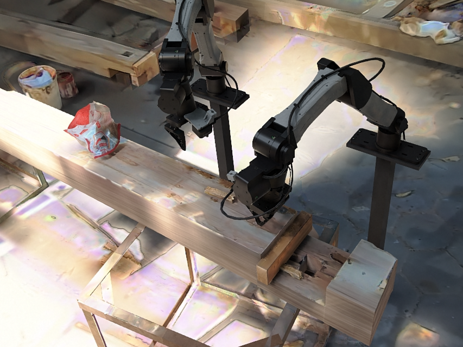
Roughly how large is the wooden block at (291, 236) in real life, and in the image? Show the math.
Real span ~ 22.5 cm
Edges: (258, 280), (310, 213)
Span in the image = sqrt((310 - 258)**2 + (280 - 213)**2) = 85 px
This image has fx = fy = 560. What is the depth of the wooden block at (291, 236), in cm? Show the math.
Distance from the camera = focal length * real span / span in the image = 560 * 22.5 / 85 = 148.2 cm
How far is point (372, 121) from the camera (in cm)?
147.0
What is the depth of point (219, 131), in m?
1.975
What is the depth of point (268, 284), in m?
1.361
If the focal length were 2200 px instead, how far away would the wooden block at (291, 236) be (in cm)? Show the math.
Distance from the camera = focal length * real span / span in the image = 2200 * 22.5 / 85 = 582.4 cm
